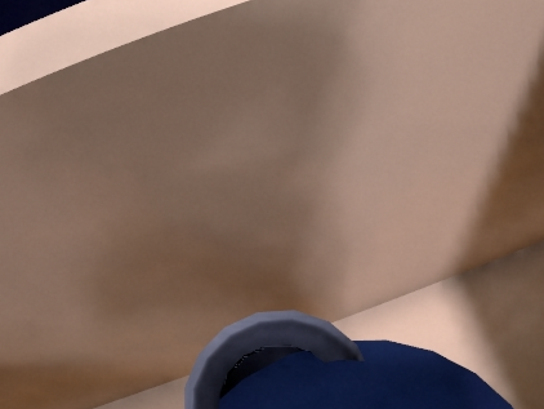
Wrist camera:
Operator: Which sits in front relative to the camera, the spot at pixel (444, 187) or the spot at pixel (10, 58)?
Robot: the spot at pixel (10, 58)
Operator: The spot at pixel (338, 87) — depth? Write numbers in words.
Robot: ten centimetres
Operator: does the camera sit more than 4.9 centimetres from the spot at pixel (373, 156)
Reply YES or NO.
Robot: YES
Operator: Can you tell how far the spot at pixel (387, 191) is from the camera? Write numbers in words.
Robot: thirteen centimetres
